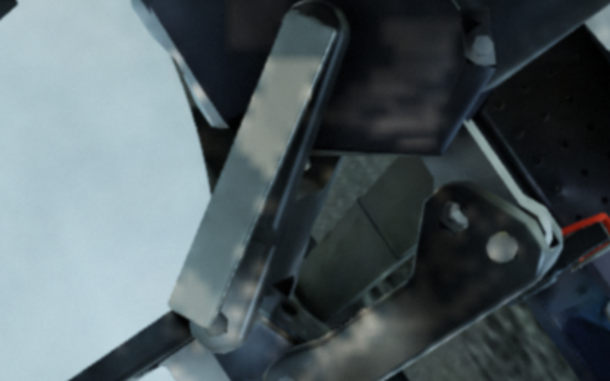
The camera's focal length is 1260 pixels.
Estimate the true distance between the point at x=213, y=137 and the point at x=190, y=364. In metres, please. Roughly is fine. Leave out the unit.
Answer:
1.46
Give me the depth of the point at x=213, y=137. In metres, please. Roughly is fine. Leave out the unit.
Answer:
1.70
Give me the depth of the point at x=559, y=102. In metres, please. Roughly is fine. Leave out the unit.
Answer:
0.95
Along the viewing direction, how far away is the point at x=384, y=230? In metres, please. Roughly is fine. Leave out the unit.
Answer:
1.31
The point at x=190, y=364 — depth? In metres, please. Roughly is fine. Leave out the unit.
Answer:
0.24
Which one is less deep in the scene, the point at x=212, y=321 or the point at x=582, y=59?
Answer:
point at x=212, y=321
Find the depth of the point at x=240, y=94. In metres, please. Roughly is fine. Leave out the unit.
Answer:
0.23
